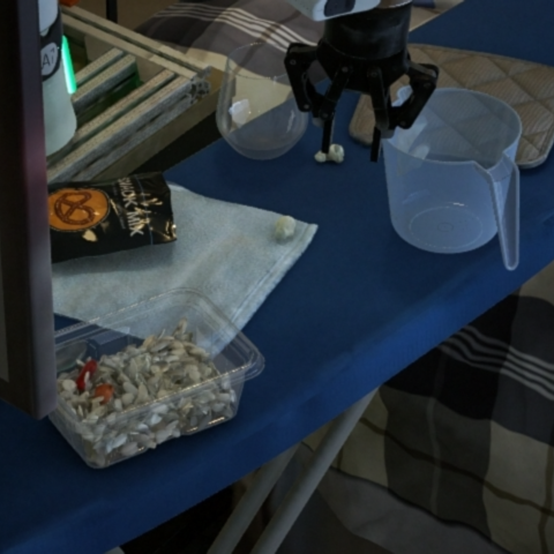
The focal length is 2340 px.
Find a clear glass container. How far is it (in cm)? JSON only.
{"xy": [253, 124], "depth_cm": 232.9}
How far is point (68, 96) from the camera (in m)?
2.479
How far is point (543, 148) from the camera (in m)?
2.367
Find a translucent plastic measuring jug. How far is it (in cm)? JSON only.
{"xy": [461, 174], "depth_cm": 215.8}
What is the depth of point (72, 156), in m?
2.476
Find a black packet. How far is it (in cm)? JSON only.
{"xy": [84, 225], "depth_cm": 223.0}
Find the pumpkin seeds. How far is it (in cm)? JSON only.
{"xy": [149, 387], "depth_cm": 202.7}
